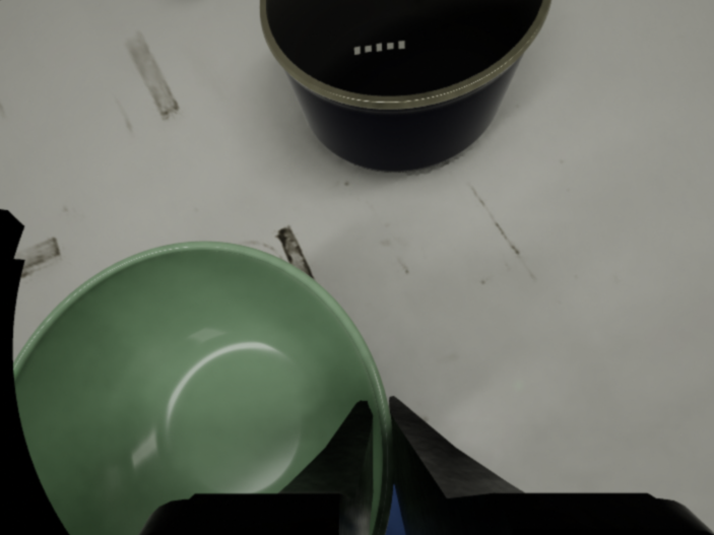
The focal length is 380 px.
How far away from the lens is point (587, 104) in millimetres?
282

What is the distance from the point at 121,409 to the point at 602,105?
0.35 m

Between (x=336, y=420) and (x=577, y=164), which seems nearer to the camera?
(x=336, y=420)

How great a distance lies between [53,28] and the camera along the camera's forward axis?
365 millimetres

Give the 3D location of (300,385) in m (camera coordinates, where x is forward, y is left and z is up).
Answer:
(0.164, 0.025, -0.052)

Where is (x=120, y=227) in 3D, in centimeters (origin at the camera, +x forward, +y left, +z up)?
(29.4, 18.8, 3.1)

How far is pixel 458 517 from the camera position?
0.07 metres

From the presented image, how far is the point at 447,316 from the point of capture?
0.25m

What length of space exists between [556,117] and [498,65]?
115 mm

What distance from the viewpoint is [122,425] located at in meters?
0.16

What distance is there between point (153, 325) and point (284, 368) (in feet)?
0.20

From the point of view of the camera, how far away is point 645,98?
27.8 cm

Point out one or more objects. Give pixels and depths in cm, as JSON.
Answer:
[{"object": "dark saucepan", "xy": [444, 138], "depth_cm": 23.9}]

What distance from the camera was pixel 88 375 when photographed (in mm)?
149

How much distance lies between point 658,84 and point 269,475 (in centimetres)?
36.0

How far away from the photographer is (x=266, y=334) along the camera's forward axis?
0.552ft

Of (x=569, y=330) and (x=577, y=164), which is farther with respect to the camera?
(x=577, y=164)

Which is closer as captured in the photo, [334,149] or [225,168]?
[334,149]
